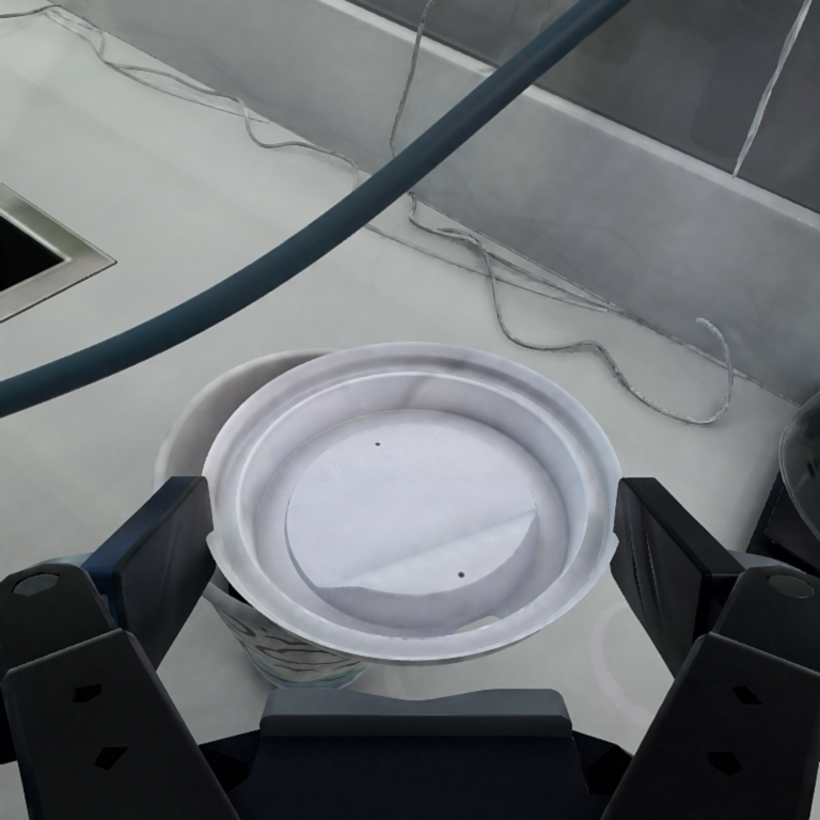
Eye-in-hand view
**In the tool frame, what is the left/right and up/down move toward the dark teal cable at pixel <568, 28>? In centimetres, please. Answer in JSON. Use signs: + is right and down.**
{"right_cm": 4.0, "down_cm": -10.7}

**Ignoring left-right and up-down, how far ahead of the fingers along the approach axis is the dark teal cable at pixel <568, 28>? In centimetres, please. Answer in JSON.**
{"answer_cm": 4.9}

